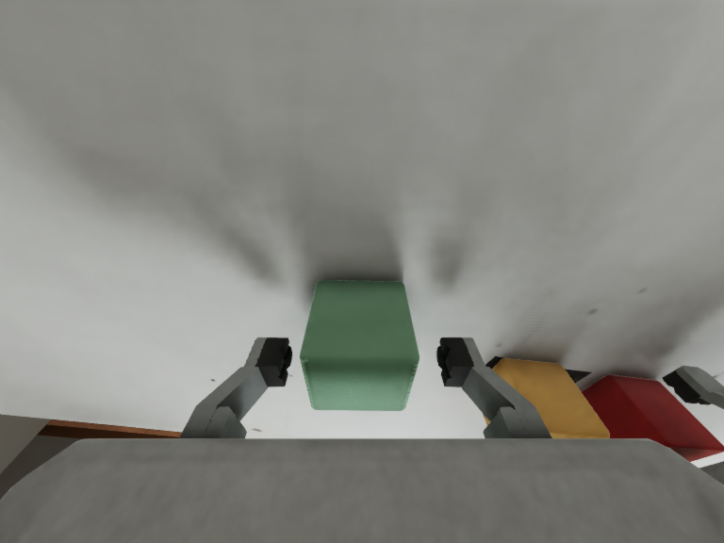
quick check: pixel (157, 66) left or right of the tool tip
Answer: left
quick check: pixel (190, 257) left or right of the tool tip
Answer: left
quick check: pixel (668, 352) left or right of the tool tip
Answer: right
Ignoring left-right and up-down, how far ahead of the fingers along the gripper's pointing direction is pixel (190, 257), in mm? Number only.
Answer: 24
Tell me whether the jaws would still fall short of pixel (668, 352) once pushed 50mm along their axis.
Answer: Nope
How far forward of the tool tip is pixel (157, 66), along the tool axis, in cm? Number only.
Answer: 2.3
